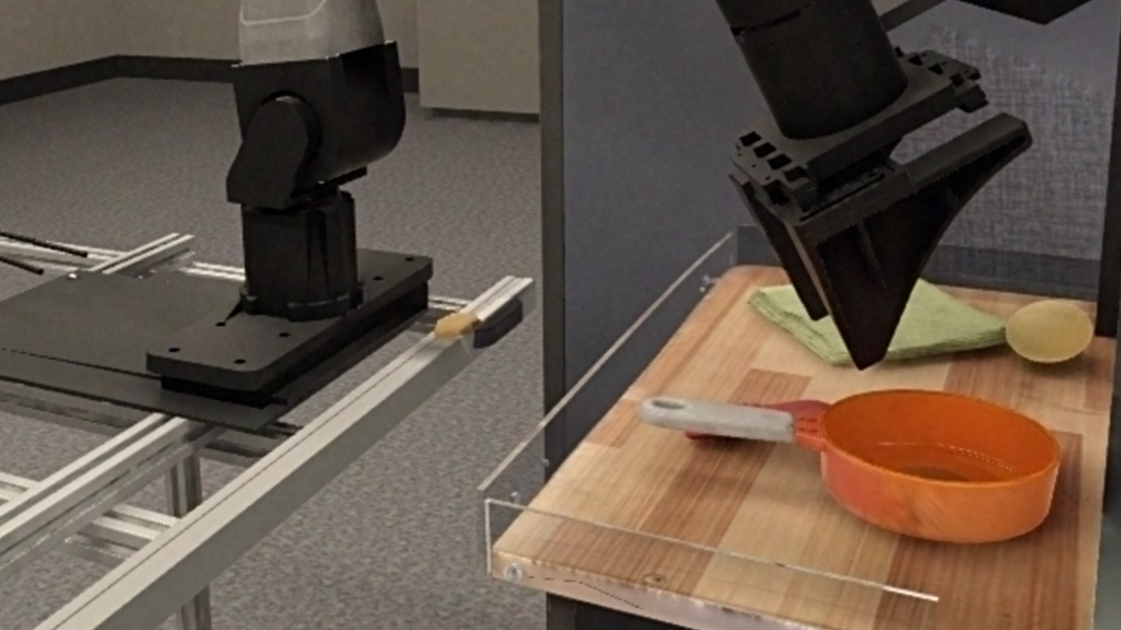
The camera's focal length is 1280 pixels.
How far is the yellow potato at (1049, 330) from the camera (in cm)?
60.3
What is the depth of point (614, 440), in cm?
58.3
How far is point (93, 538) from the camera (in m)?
0.579
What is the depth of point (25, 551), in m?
0.533
